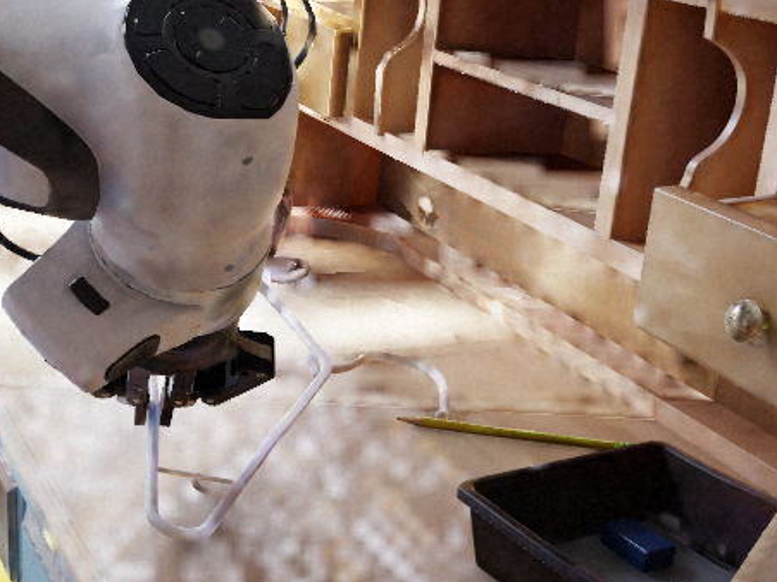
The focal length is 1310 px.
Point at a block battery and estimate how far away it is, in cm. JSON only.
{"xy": [633, 538], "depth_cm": 79.5}
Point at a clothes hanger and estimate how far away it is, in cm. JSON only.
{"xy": [323, 359], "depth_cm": 95.1}
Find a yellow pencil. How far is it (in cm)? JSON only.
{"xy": [602, 445], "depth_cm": 95.3}
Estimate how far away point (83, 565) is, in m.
0.730
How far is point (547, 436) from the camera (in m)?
0.954
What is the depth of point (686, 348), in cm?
69.9
